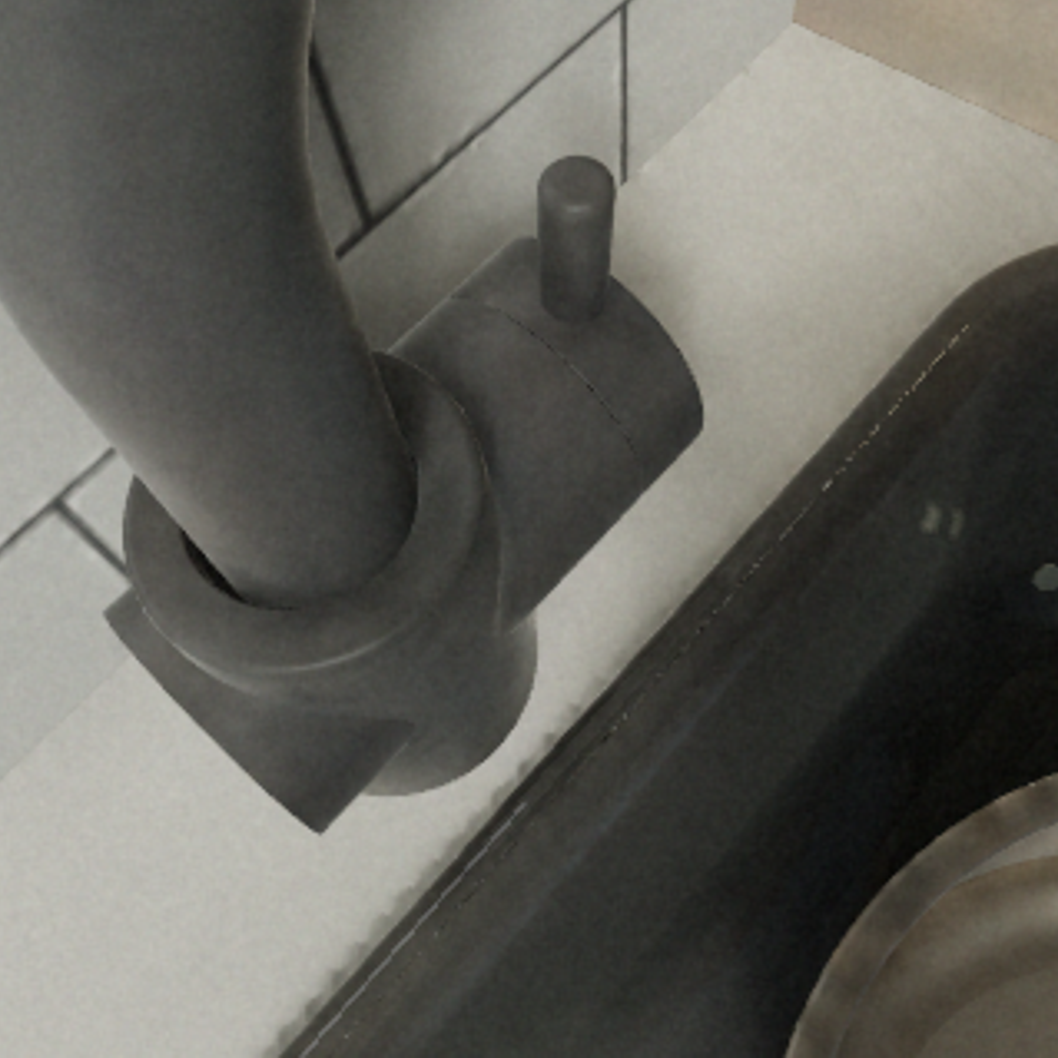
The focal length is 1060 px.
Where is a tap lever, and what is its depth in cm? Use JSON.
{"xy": [548, 290], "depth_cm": 10.7}
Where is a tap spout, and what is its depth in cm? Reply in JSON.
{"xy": [121, 18], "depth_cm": 4.4}
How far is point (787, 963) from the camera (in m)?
0.169
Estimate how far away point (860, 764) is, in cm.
17.8
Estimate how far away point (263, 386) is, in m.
0.066
